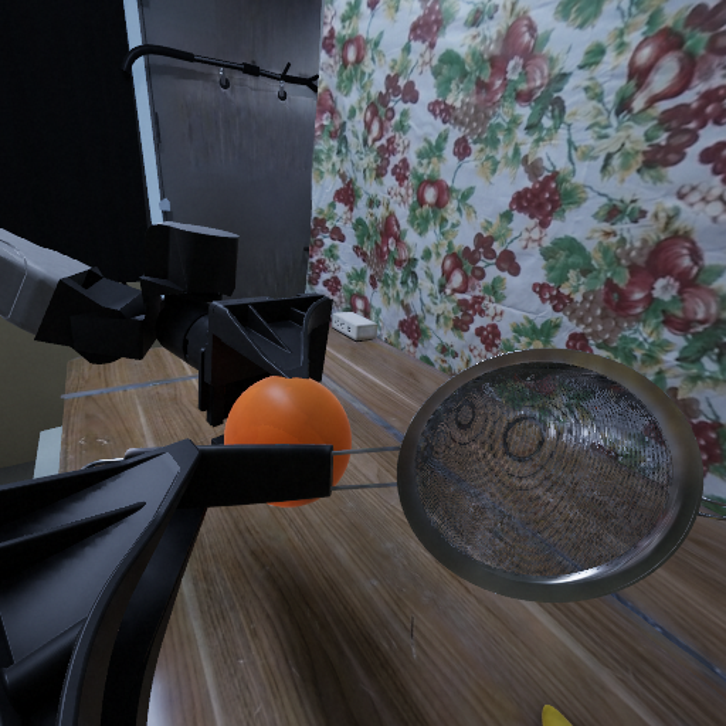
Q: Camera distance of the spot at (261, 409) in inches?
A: 8.3 in
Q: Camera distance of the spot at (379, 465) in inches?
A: 23.5 in
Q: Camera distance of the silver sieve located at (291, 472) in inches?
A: 7.6 in
